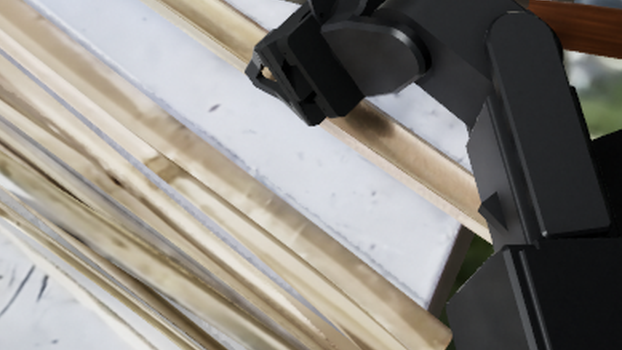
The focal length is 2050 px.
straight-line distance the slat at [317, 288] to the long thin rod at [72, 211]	0.17 m
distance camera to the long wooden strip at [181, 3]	1.44 m
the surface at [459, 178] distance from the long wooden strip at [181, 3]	0.24 m
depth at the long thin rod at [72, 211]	1.34 m
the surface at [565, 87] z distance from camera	1.20 m
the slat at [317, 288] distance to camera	1.32 m
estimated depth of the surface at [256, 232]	1.34 m
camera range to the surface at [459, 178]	1.38 m
